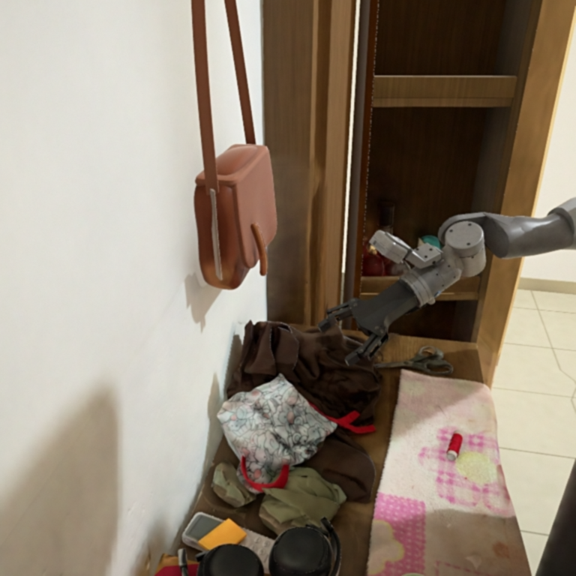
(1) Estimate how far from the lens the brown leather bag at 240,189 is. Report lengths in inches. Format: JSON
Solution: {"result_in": 27.1}
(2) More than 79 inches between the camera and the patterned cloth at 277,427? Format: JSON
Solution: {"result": false}
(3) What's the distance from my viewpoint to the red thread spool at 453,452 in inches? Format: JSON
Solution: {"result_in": 34.2}
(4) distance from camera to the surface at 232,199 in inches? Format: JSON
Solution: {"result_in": 26.8}
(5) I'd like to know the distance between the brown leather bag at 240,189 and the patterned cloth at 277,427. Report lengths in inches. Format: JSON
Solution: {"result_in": 14.5}
